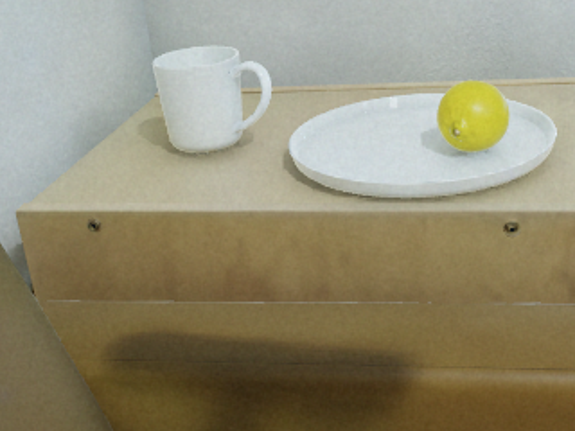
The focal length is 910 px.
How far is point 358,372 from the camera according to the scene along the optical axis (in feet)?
2.118

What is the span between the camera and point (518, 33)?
3.865 feet

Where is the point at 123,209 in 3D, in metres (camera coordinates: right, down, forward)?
(-0.152, -0.006, 0.847)

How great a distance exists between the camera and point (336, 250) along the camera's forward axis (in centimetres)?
81.0

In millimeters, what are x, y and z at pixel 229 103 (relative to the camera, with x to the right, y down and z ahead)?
(-61, -117, 947)

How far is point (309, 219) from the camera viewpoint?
0.804 m

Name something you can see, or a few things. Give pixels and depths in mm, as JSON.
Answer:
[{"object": "white mug", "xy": [185, 74], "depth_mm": 918}, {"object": "round white dish", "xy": [363, 149], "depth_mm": 917}, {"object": "yellow fruit", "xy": [473, 128], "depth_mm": 845}]

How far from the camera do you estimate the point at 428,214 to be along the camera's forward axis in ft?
2.546

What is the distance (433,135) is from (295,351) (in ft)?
1.148

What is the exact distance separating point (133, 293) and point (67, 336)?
147 mm

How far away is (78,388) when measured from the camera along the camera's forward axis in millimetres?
671

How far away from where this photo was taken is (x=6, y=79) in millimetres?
938

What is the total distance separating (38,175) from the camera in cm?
100.0

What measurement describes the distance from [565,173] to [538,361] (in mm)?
260
